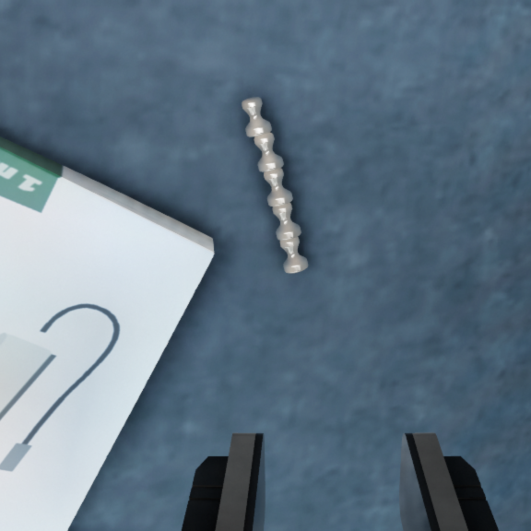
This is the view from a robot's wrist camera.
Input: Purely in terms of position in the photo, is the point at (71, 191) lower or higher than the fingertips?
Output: Higher
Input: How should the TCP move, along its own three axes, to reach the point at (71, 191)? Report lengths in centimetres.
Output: Left: 10.0 cm, up: 2.0 cm, forward: 17.1 cm
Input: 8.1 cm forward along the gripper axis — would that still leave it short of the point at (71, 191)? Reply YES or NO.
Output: YES
